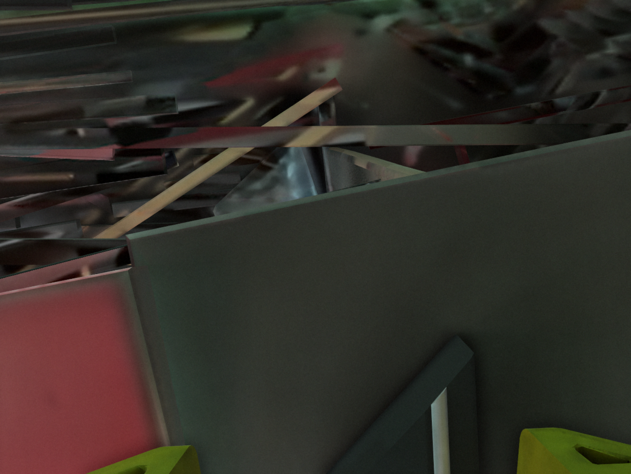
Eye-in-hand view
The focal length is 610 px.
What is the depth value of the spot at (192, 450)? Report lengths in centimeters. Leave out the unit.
9.1
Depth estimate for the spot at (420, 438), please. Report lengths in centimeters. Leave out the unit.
9.4
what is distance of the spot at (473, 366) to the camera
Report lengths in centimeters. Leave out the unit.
9.5
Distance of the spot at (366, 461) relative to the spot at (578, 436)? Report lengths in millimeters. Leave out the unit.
33
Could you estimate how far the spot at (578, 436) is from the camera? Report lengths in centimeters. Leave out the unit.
8.3
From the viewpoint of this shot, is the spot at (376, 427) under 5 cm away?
No.
